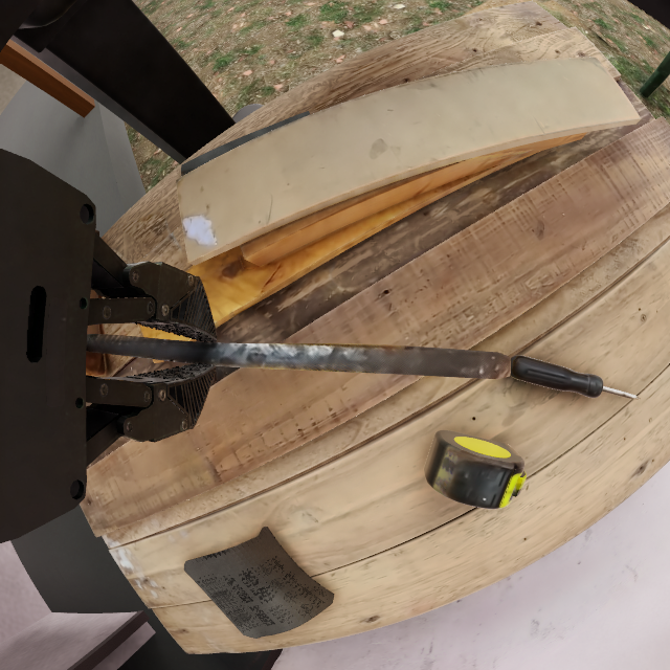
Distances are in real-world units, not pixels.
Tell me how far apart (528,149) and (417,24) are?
174.5 cm

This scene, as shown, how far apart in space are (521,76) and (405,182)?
0.15 meters

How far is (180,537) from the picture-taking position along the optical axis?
30.3 centimetres

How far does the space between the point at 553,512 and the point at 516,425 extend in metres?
0.10

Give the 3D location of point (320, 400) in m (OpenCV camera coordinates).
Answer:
(-0.011, 0.050, 0.260)

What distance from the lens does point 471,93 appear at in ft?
0.67

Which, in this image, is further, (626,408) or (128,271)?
(626,408)

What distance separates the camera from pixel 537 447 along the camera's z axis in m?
0.24

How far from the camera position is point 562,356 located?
0.24 meters

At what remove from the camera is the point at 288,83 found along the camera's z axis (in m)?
1.33

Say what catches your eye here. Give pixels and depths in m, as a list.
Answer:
- yellow wooden plank [232,286]: 0.281 m
- dark steel file [318,357]: 0.177 m
- cream wooden board [419,126]: 0.211 m
- light orange wooden plank [355,210]: 0.241 m
- grey sandpaper sheet [260,570]: 0.281 m

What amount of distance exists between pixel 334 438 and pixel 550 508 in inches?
8.14

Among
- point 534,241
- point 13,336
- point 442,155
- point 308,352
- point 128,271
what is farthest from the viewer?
point 534,241

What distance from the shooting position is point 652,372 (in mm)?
219

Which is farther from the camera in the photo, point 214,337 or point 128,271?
point 214,337

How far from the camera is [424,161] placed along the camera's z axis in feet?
0.69

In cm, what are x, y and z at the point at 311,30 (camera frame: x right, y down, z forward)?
(-12.7, -163.3, 132.0)

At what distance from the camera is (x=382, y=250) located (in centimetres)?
27.4
